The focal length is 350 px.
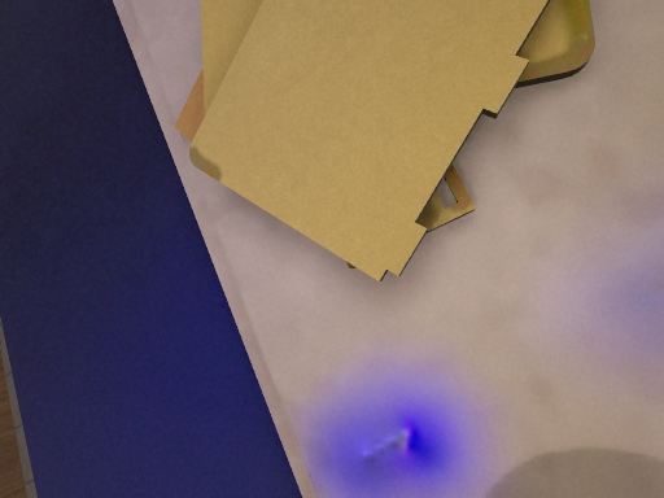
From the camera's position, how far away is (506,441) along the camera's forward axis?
8.4 cm

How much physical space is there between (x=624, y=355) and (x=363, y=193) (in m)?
0.066

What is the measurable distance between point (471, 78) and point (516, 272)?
46mm

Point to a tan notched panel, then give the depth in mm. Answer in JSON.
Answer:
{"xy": [278, 125], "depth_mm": 96}

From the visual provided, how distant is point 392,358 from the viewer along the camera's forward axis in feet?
0.316

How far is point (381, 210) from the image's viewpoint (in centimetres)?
8.5

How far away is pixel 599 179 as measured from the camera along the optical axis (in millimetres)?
79

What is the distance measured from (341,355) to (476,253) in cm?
4.7

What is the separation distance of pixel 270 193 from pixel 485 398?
7.5cm

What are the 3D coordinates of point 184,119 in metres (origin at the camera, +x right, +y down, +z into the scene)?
(-0.054, -0.047, 0.130)

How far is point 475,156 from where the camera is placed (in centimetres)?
9.0

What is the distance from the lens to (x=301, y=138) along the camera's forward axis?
9.3 centimetres

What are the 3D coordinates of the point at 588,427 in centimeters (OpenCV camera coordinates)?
(5.6, 3.9, 7.7)

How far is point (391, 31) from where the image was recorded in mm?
87

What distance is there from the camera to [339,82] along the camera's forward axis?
0.091 meters

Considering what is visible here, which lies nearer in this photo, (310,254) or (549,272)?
(549,272)

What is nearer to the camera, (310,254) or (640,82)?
(640,82)

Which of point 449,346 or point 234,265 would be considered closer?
point 449,346
